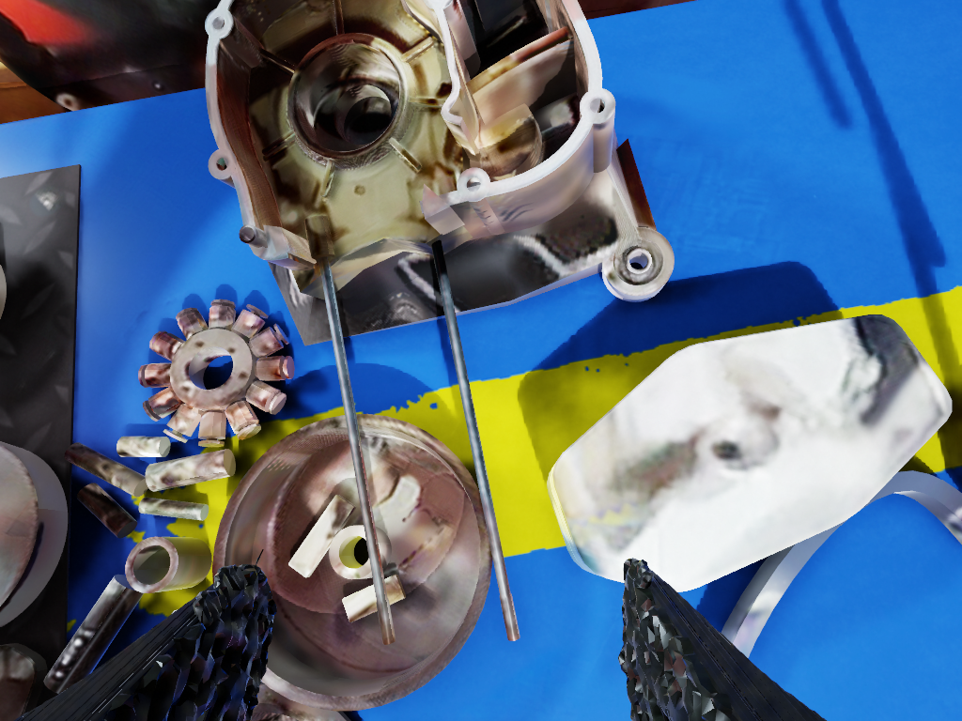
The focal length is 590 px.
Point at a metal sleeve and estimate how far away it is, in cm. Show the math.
Position in the image: (187, 561)
Opposite edges: (125, 565), (211, 565)
Size in the image = 211 - 125 = 86 px
Actual size ~ 4.4 cm
Depth = focal length * actual size / size in the image = 590 * 4.4 / 86 = 30.2 cm
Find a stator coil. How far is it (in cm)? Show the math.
Position in the image: (256, 365)
Opposite edges: (171, 418), (261, 328)
Size in the image = sqrt((261 - 171)**2 + (418 - 328)**2) = 127 px
Actual size ~ 7.2 cm
Depth = focal length * actual size / size in the image = 590 * 7.2 / 127 = 33.4 cm
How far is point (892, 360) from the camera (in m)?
0.299
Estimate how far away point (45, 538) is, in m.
0.319
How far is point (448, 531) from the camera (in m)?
0.326
